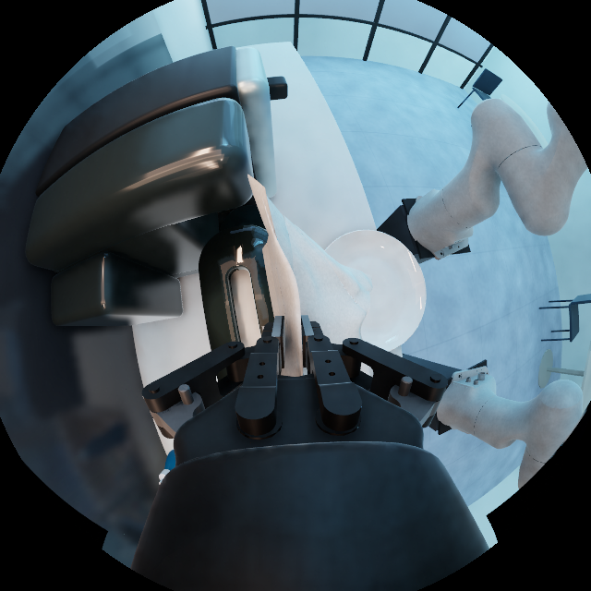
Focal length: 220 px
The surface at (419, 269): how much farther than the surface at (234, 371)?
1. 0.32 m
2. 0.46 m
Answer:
1.
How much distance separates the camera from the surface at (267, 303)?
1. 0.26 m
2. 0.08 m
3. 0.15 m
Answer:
1.
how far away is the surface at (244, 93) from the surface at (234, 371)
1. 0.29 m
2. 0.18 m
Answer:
1.
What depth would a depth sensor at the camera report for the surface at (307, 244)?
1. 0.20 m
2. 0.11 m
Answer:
1.
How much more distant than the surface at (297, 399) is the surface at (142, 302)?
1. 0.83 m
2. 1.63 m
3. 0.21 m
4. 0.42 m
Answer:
3.
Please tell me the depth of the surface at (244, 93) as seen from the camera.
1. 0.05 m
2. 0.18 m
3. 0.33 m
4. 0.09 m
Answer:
2.
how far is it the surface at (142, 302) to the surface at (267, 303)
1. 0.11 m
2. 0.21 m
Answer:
2.
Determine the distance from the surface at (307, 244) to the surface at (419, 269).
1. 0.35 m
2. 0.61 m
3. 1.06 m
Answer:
1.
